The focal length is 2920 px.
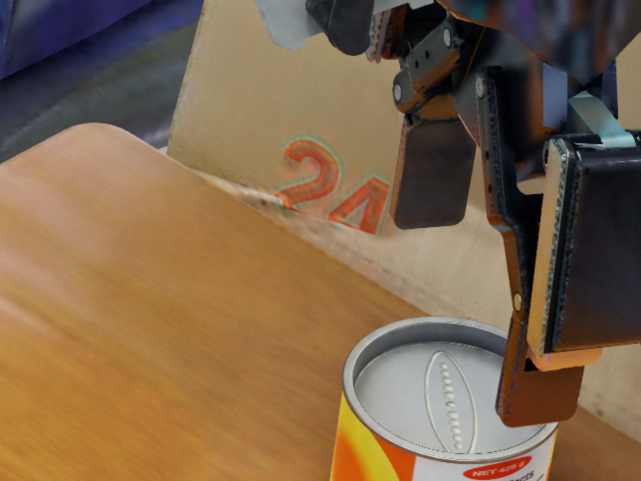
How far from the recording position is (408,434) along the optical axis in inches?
33.23

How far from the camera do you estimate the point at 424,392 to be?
0.860 metres

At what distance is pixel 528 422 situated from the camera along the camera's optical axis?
79.2 cm

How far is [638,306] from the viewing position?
2.440 feet

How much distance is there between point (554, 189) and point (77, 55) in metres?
0.824

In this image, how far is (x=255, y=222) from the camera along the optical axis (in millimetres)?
1001

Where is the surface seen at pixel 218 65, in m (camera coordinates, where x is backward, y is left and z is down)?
(-1.029, 0.036, -0.062)

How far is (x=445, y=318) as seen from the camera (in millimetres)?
877

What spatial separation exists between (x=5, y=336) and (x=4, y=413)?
1.50 inches

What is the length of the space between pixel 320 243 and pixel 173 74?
52.2cm

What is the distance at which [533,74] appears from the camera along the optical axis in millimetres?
747

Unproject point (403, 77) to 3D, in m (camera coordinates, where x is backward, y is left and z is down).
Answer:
(-0.835, -0.024, -0.047)

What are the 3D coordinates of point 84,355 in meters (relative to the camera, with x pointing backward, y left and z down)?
(-0.935, 0.076, 0.037)

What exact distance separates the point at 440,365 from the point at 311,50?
172mm

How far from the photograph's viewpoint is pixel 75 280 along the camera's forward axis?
96.5cm

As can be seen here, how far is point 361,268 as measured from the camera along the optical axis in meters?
1.013

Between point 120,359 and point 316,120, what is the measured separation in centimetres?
12.5
